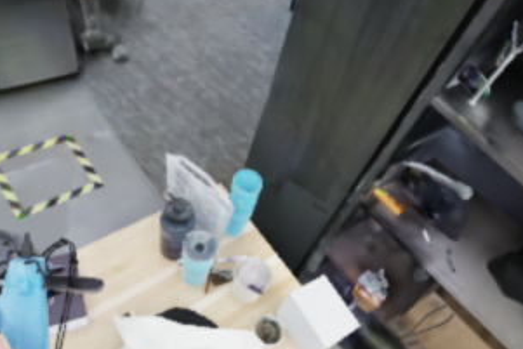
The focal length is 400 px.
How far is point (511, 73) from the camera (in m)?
1.085
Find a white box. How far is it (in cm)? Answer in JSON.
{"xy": [304, 311], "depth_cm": 98.6}
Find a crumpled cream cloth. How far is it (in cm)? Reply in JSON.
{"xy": [158, 337], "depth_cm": 86.2}
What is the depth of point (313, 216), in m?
1.491
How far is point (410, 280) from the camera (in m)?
1.576
